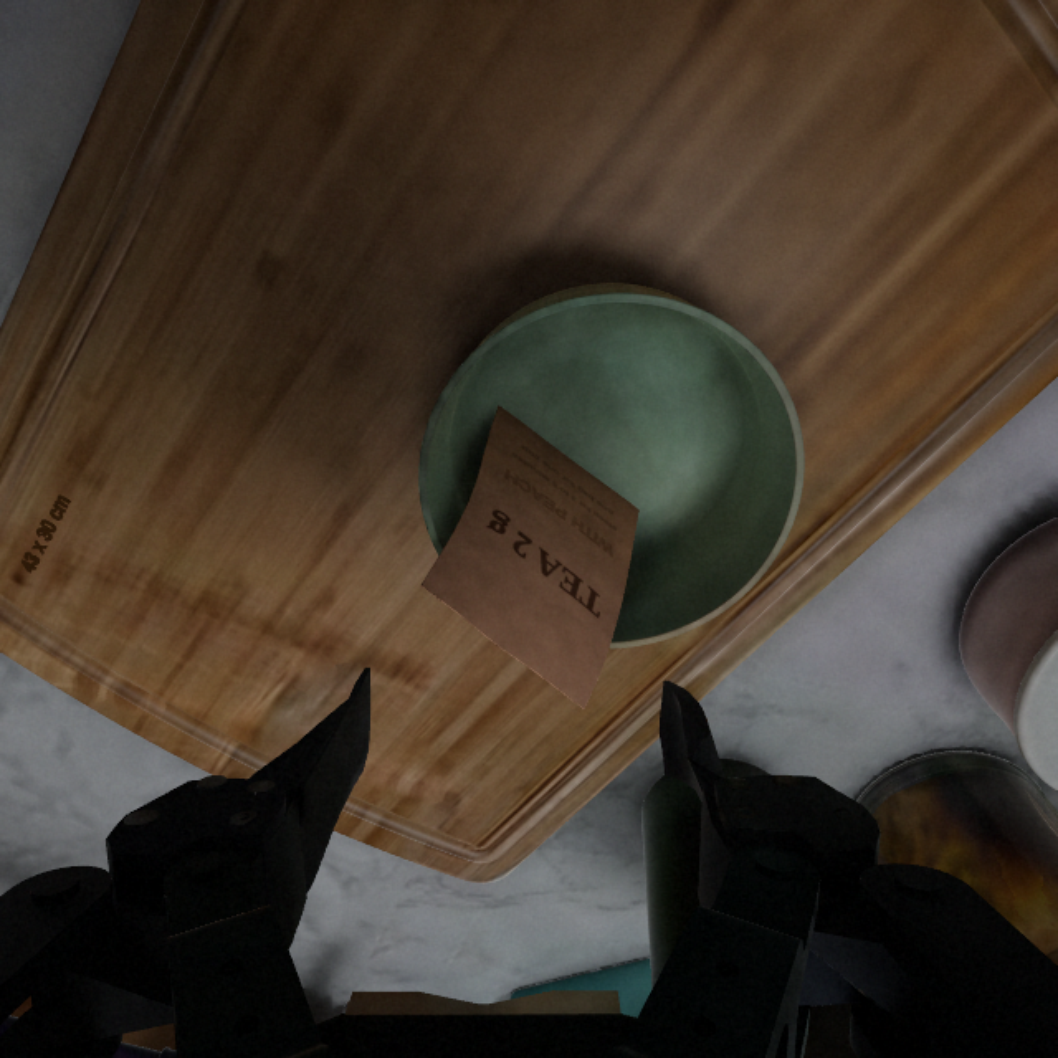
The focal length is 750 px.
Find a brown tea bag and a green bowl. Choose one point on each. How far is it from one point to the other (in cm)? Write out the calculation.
Brown tea bag: pixel (566, 534), depth ≈ 24.8 cm
Green bowl: pixel (686, 453), depth ≈ 26.7 cm
Gap in the image plane ≈ 5.3 cm
Depth gap = 26.7 − 24.8 = 1.9 cm
Total distance = √(gap in the image plane² + depth gap²) = √(5.3² + 1.9²) = 5.6 cm
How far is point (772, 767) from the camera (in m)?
0.366
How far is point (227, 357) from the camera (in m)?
0.258
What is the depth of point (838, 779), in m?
0.369
